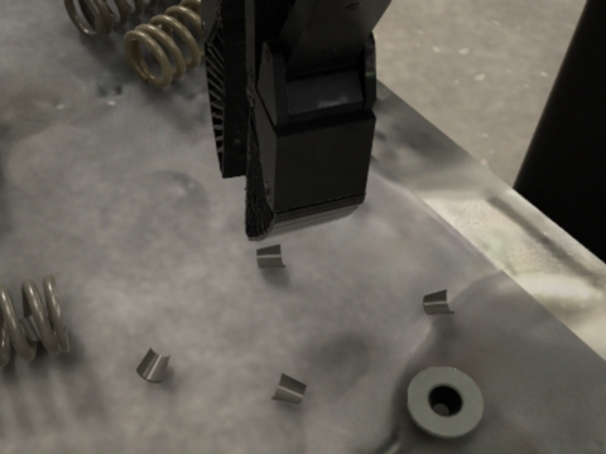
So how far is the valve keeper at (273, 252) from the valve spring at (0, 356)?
It's about 100 mm.
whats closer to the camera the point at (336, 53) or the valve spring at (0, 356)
It looks like the point at (336, 53) is nearer.
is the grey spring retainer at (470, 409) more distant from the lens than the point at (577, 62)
Nope
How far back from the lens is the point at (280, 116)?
Close to 228 mm.
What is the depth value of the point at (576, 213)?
Roughly 858 mm.
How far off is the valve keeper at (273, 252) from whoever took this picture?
I'd estimate 343 mm.
